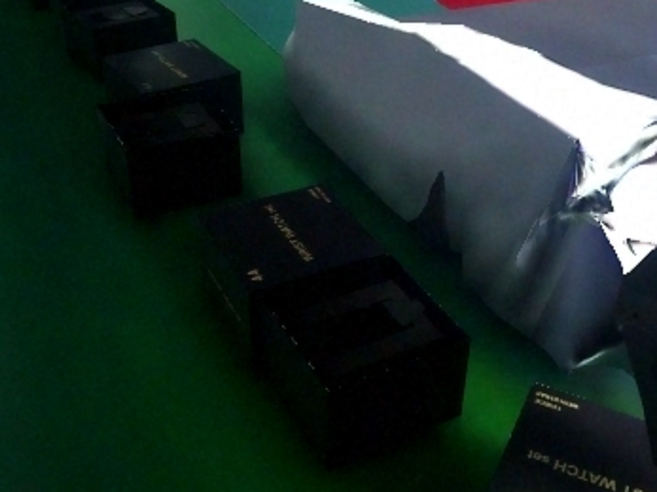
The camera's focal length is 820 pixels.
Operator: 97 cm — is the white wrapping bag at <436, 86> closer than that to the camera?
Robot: yes
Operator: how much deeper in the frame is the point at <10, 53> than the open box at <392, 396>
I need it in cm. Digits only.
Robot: 50.1
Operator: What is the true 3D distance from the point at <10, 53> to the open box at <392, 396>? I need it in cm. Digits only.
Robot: 71.1
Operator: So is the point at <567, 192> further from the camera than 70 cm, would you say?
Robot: no
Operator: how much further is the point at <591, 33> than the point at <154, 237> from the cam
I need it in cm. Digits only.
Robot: 13.1
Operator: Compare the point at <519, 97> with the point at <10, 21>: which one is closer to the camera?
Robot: point at <519, 97>
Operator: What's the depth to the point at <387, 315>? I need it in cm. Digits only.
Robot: 51.3
